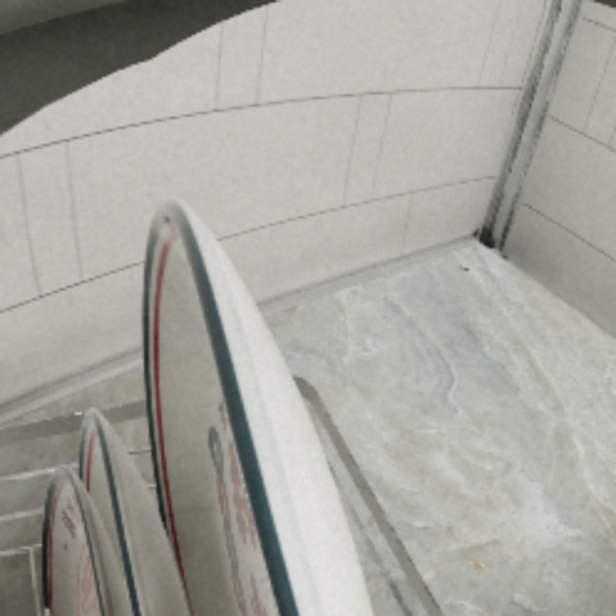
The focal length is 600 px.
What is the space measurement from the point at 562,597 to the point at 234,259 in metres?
0.398

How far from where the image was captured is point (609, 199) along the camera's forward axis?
62.8cm

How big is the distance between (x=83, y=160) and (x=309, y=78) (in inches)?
7.85

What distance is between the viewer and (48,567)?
0.937 ft

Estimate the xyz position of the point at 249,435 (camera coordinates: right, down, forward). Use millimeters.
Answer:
(-7, 14, 66)

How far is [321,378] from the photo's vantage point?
0.510 meters

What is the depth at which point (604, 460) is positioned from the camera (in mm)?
454

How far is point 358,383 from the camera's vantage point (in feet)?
1.669

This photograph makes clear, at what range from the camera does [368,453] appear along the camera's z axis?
1.471 ft

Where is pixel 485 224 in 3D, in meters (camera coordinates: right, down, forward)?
(0.230, -0.112, 0.763)

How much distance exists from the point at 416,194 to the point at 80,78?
2.181ft

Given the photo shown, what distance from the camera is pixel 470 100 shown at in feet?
2.026

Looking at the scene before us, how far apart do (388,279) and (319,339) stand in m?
0.130

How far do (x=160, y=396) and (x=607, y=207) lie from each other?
596 mm

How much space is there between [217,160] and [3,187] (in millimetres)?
176

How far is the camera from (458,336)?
22.51 inches

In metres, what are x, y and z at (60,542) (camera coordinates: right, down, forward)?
(-0.131, 0.114, 0.276)

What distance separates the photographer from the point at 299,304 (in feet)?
1.937
